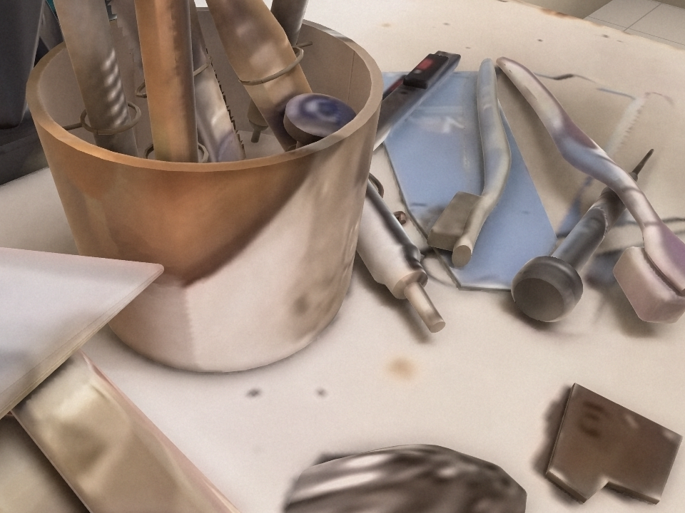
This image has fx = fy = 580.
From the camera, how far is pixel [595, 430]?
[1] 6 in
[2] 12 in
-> 1
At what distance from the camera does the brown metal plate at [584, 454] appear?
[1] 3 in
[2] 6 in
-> 2
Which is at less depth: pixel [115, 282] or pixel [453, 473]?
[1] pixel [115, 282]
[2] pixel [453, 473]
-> 1
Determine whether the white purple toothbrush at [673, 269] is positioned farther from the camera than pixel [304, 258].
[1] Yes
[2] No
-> 1
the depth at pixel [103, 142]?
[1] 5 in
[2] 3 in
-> 1
